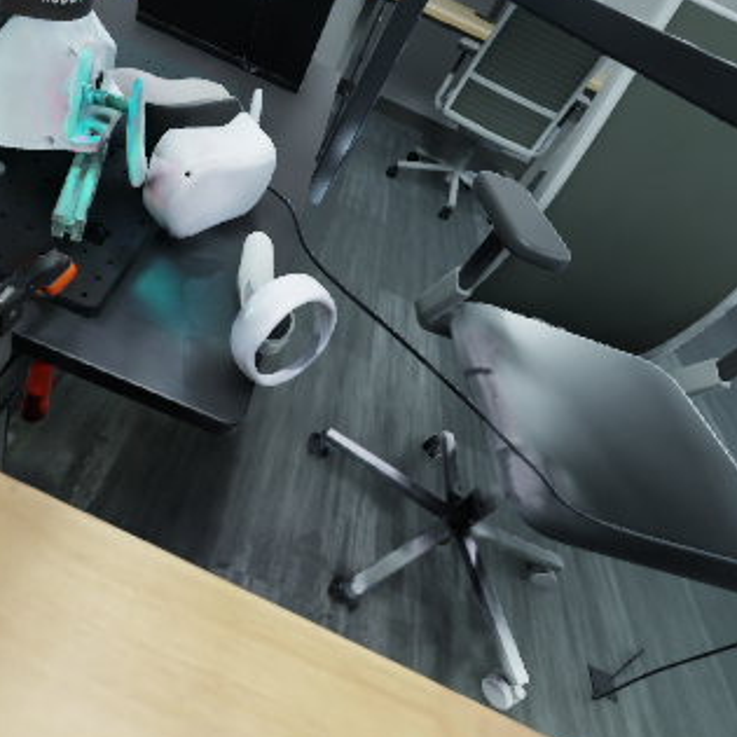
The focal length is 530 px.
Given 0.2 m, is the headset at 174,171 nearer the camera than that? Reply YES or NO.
NO
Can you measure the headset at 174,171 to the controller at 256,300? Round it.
about 0.17 m
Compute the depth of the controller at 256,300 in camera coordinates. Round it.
about 0.38 m
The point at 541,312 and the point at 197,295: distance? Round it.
about 0.91 m
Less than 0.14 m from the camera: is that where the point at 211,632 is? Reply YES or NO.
NO
